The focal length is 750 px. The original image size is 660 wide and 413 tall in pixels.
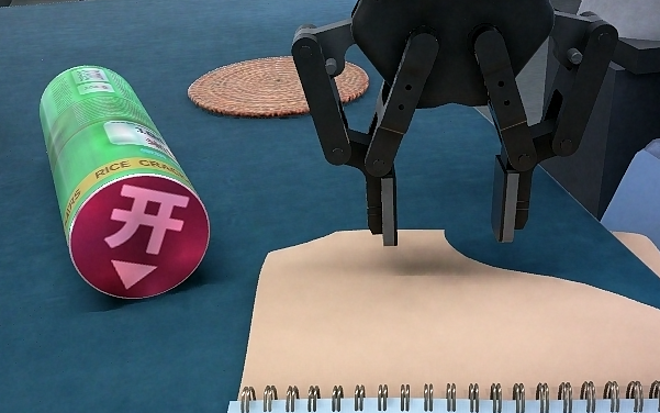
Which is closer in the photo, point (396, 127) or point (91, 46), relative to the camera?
point (396, 127)

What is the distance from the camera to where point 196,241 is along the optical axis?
359 mm

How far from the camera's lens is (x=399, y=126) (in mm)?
320

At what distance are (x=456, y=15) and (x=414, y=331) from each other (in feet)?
0.438

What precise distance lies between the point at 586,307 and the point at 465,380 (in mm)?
78

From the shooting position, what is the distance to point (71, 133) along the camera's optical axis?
40.0 cm

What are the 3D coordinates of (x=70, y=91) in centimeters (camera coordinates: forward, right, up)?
(45.5, -15.8, 7.0)

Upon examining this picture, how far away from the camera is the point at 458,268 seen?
0.371 metres

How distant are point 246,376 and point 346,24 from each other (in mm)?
151

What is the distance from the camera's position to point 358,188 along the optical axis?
46.1 centimetres

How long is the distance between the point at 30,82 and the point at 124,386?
476mm

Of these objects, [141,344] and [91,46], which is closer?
[141,344]

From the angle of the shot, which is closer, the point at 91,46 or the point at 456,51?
the point at 456,51

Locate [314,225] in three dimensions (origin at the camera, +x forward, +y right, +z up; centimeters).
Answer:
(42.0, -0.9, -1.1)

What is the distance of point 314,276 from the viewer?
0.364 m

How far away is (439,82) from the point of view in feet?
1.040

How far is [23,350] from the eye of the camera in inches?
12.99

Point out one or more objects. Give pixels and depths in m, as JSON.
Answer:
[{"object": "brown round woven trivet", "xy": [247, 87], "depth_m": 0.633}, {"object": "green canister", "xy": [155, 235], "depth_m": 0.350}]
